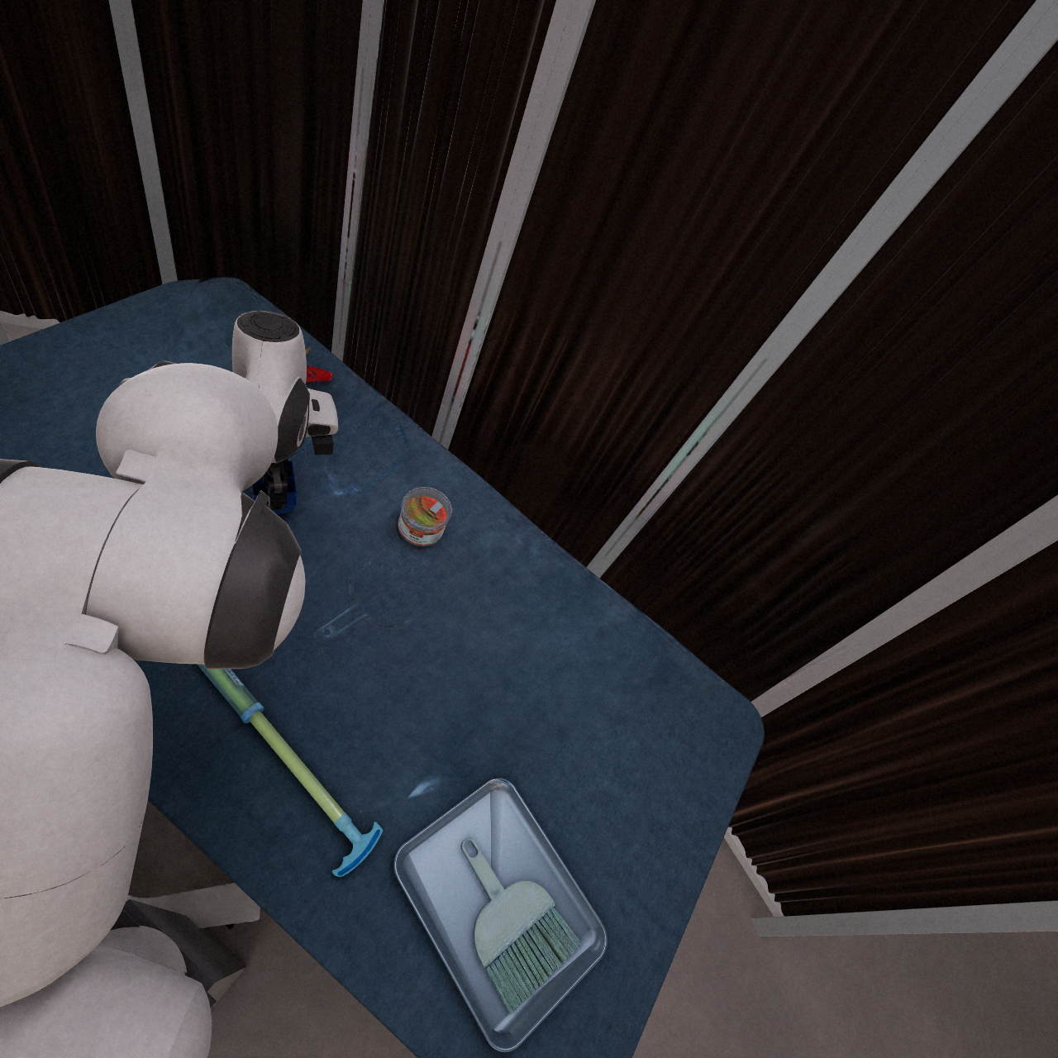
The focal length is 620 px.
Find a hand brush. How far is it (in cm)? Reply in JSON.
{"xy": [500, 916], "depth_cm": 82.7}
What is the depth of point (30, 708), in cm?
30.1
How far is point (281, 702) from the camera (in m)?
0.895
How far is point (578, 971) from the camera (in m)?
0.819
